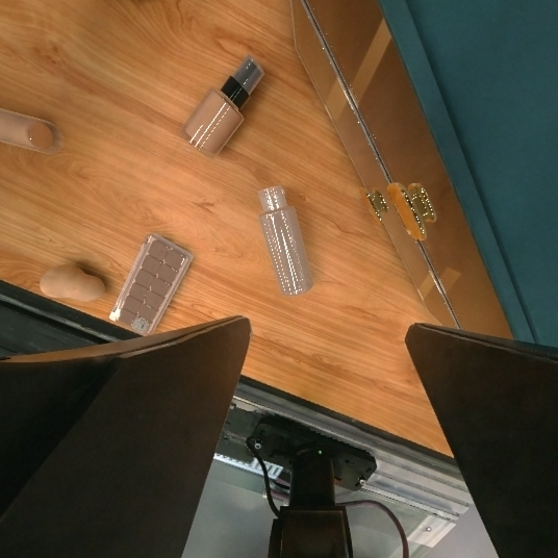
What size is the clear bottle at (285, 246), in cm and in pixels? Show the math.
Physical span ≈ 9.4 cm
Edge pixels: (275, 209), (299, 294)
Span in pixels = √((299 - 275)² + (294 - 209)²) = 88 px
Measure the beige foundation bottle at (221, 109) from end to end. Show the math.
Physical span ≈ 7.0 cm
Edge pixels: (193, 147), (240, 85)
Span in pixels = √((240 - 193)² + (147 - 85)²) = 78 px
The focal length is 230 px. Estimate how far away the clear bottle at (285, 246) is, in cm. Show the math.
Depth = focal length × physical span / span in pixels = 230 × 9.4 / 88 = 24.6 cm
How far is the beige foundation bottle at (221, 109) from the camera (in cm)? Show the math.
Depth = focal length × physical span / span in pixels = 230 × 7.0 / 78 = 20.6 cm
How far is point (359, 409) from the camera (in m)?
0.345
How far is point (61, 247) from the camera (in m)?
0.276
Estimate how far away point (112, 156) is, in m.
0.249
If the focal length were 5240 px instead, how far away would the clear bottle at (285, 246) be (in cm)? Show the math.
Depth = focal length × physical span / span in pixels = 5240 × 9.4 / 88 = 559.7 cm
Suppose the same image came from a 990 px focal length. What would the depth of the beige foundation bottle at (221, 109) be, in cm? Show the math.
Depth = focal length × physical span / span in pixels = 990 × 7.0 / 78 = 88.8 cm
